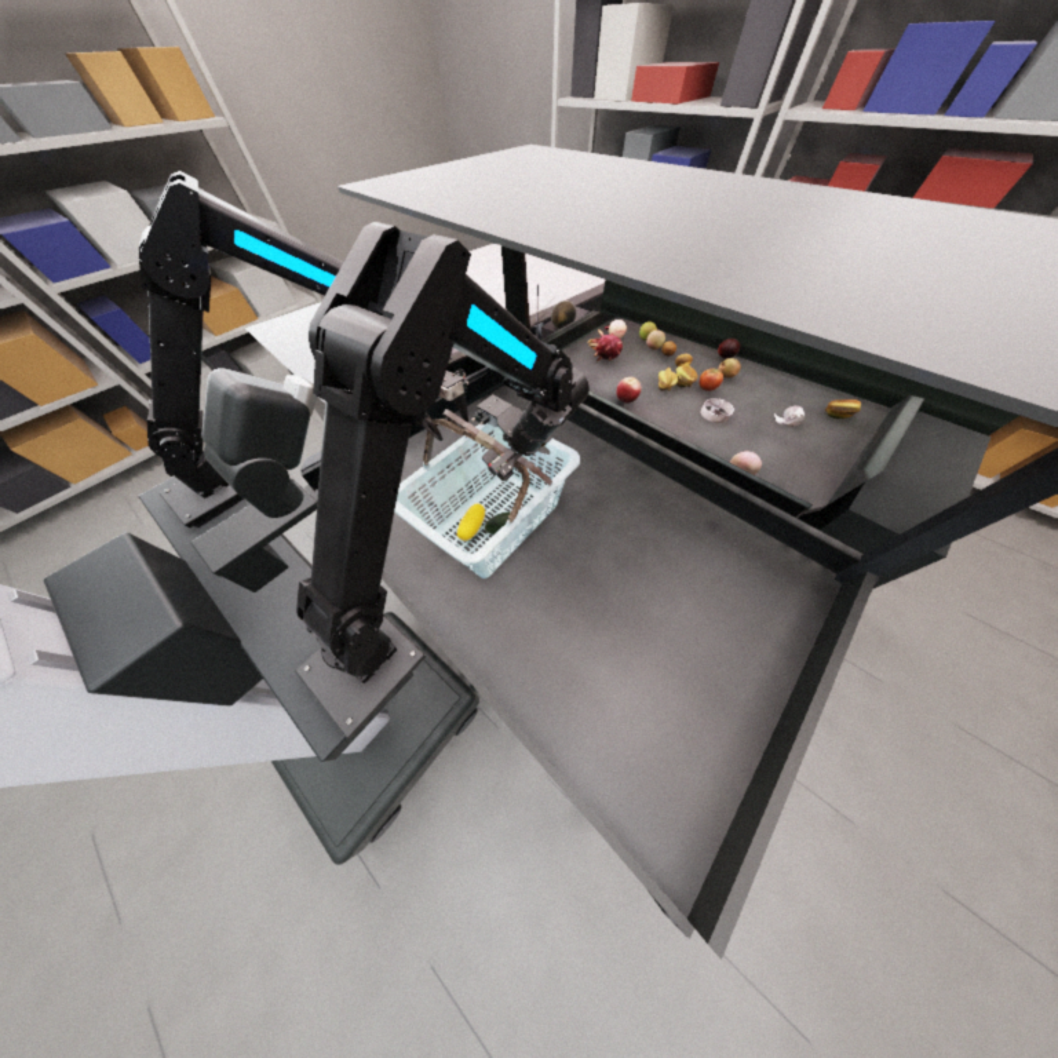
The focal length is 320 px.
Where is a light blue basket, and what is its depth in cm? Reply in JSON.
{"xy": [518, 520], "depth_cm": 69.7}
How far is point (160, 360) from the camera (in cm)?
44.1
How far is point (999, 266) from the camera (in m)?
0.471
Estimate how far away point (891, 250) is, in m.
0.514
